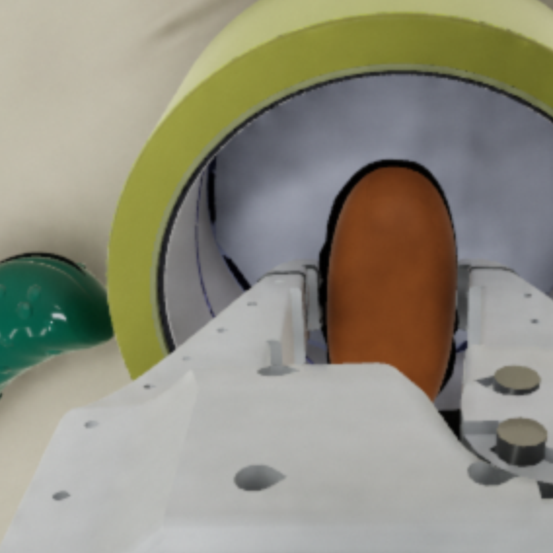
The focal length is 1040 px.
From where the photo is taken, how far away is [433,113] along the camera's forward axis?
20.2cm

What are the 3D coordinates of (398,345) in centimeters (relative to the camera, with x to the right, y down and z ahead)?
(2.0, 1.1, 17.1)

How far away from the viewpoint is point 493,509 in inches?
3.50

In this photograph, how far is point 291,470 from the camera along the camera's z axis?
0.096m

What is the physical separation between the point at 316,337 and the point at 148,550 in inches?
5.49

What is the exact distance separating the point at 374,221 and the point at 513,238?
0.060m

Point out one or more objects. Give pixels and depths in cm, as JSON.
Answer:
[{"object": "brown oval toy", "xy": [400, 236], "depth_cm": 16.3}]

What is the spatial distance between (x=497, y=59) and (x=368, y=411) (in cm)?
7.1

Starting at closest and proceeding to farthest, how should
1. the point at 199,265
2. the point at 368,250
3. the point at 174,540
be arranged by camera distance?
1. the point at 174,540
2. the point at 368,250
3. the point at 199,265

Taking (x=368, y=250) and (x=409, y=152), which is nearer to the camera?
(x=368, y=250)

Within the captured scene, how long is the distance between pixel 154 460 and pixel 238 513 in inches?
0.63

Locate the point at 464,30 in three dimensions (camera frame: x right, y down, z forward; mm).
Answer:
(28, -37, 151)

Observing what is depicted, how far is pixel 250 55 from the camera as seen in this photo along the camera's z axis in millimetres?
156

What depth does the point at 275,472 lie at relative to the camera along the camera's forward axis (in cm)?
9.6

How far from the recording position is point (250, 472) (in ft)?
0.320

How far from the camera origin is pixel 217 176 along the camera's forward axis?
213 millimetres

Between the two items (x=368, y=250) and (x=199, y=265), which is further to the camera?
(x=199, y=265)

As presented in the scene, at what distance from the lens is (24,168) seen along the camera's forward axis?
0.720ft
